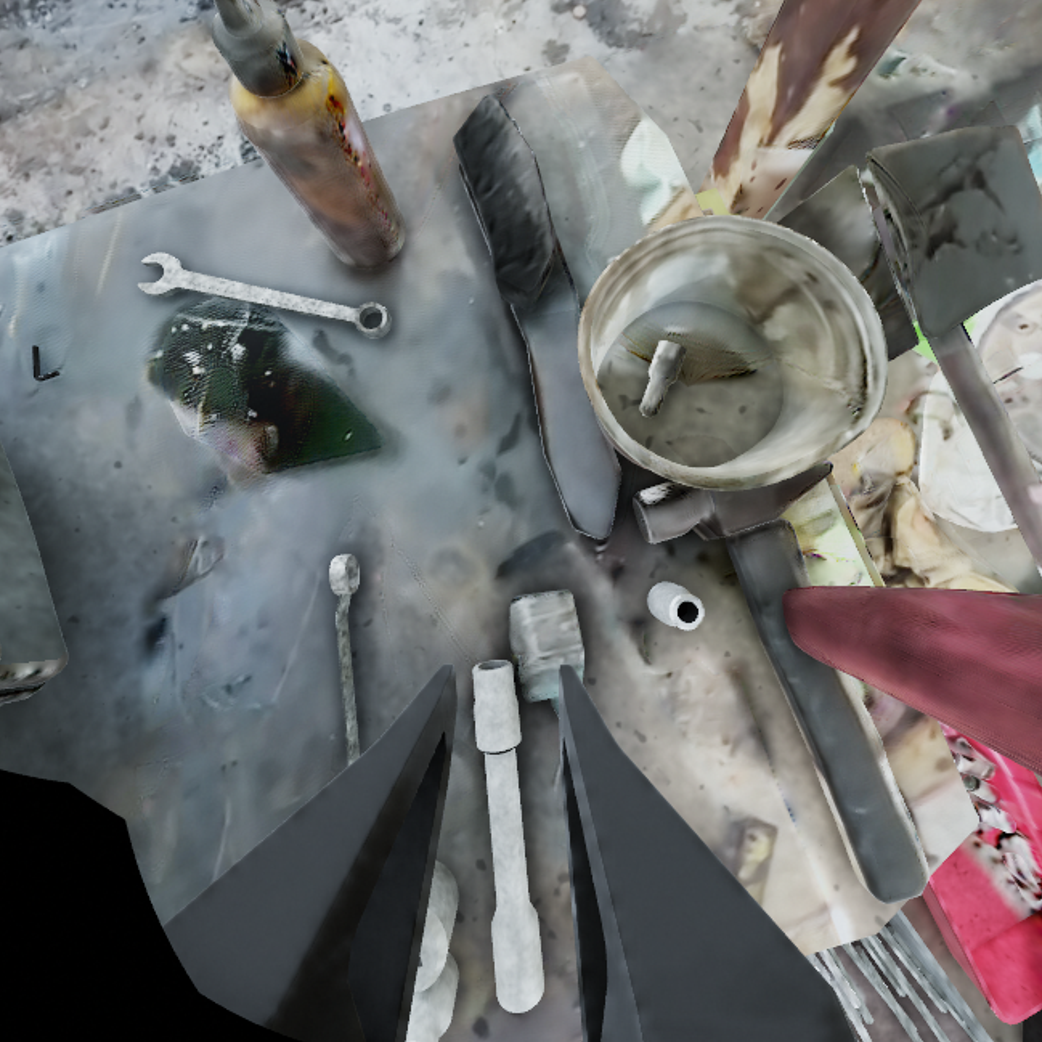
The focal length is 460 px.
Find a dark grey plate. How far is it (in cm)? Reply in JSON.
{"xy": [997, 217], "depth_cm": 25.4}
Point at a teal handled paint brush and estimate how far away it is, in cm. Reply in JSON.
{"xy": [537, 655], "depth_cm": 23.7}
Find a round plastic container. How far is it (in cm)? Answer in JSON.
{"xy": [773, 288], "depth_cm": 19.8}
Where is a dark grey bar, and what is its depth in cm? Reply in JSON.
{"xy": [887, 848], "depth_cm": 21.8}
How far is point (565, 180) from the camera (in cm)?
28.9
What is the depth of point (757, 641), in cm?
25.0
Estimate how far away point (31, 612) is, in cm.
20.9
